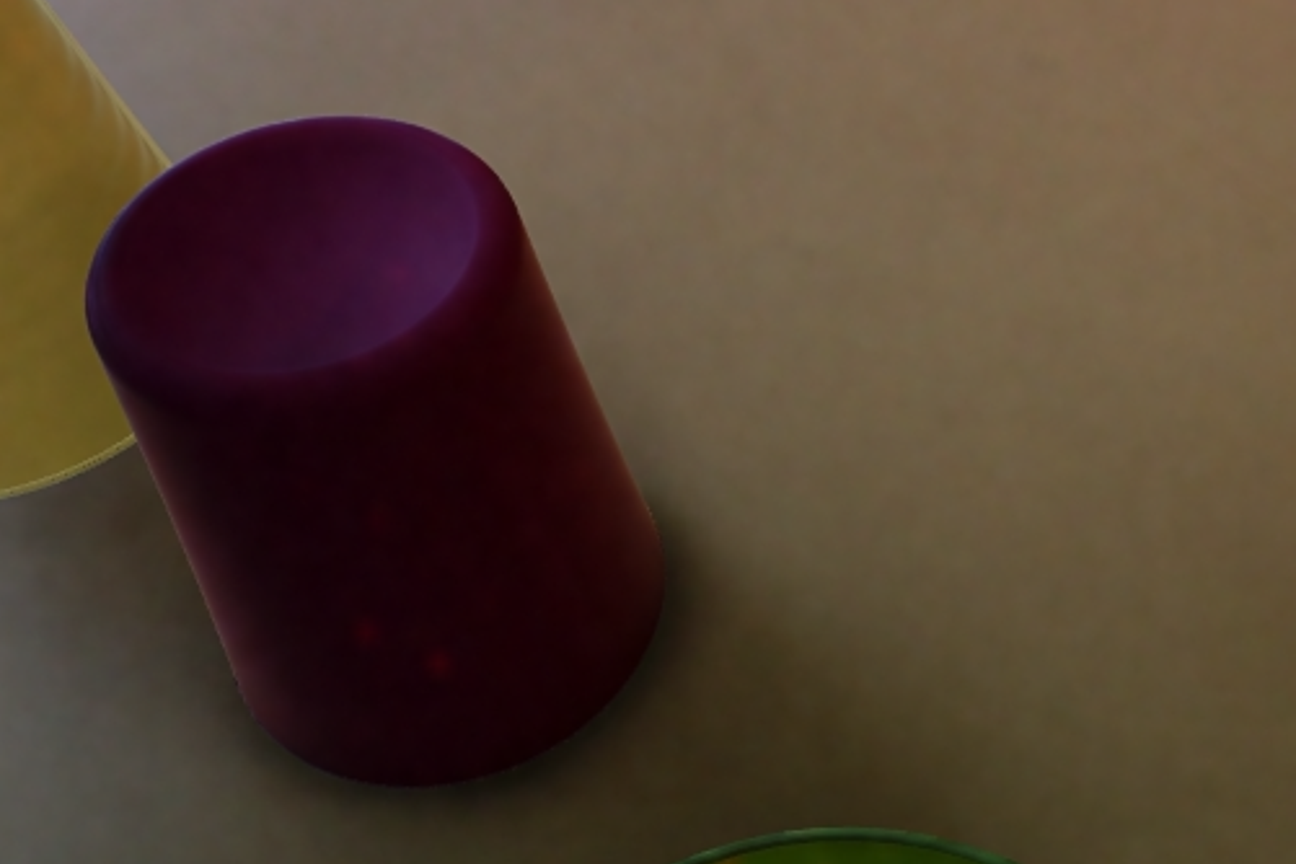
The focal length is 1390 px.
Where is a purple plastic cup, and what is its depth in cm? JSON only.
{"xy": [342, 342], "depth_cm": 17.1}
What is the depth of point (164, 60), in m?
0.338
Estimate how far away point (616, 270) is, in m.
0.297
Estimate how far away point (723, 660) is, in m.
0.242
